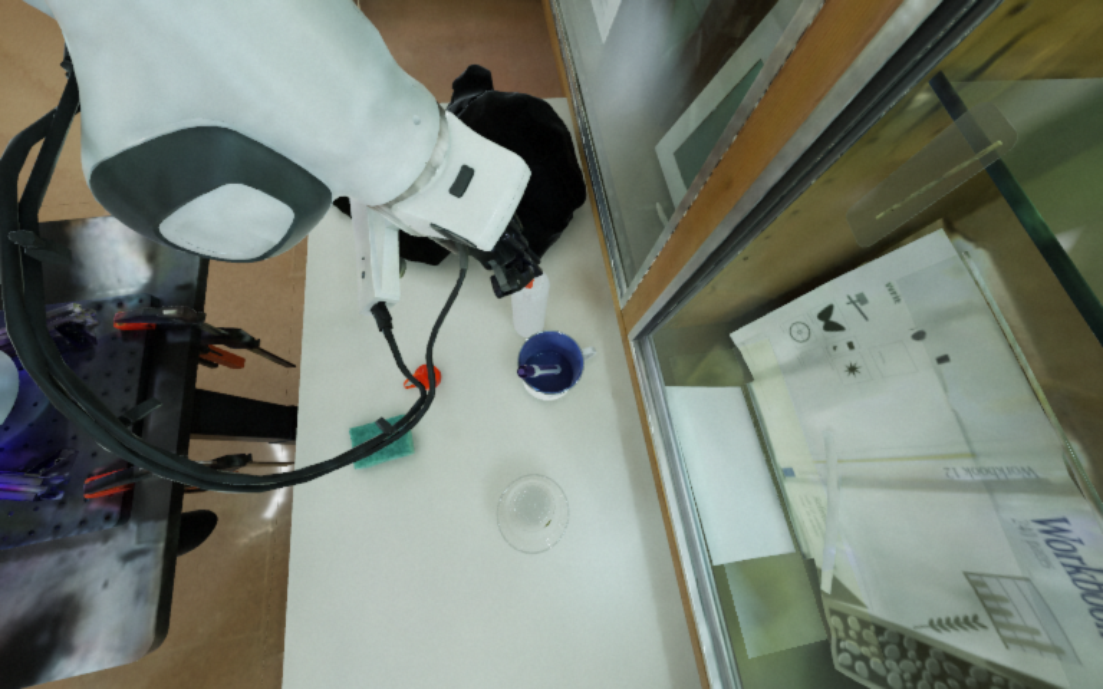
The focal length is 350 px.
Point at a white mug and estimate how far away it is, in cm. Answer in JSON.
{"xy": [555, 385], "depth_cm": 57.7}
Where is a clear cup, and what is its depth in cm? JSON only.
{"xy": [539, 527], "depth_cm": 50.3}
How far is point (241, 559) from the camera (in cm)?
111.0
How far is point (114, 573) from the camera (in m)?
0.401
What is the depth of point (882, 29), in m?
0.146
